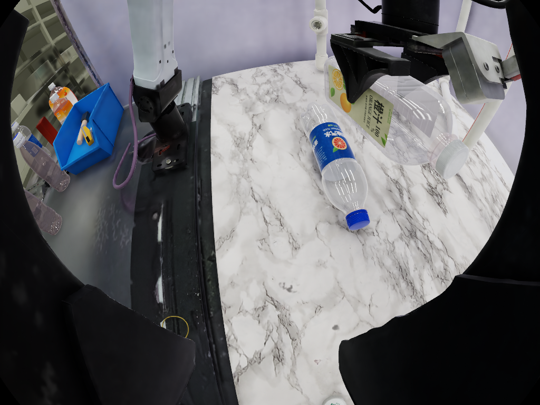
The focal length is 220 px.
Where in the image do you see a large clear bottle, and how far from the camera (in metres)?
(415,114), 0.156 metres

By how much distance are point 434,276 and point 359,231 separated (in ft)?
0.46

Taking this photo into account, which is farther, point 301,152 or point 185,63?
point 185,63

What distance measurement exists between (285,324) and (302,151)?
28.0cm

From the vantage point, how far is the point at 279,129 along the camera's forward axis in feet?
1.36

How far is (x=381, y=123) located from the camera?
198 mm

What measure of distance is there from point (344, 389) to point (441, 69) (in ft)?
1.27

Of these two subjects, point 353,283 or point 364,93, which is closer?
point 364,93

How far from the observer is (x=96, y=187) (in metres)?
0.40

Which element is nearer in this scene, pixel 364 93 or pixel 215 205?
pixel 364 93

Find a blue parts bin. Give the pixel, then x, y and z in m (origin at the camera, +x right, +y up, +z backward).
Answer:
[94,103], at (-0.534, 0.303, -0.478)

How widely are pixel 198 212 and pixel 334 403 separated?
1.138ft

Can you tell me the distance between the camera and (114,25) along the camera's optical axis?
359mm

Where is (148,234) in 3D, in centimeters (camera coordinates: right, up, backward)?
(-20.1, -5.3, -32.6)

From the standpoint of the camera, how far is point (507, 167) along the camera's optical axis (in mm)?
320

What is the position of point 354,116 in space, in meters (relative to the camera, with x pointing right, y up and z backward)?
(0.103, 0.106, -0.245)

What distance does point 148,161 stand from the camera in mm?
413

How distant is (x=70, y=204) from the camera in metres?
0.39

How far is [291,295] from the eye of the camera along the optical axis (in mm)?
267
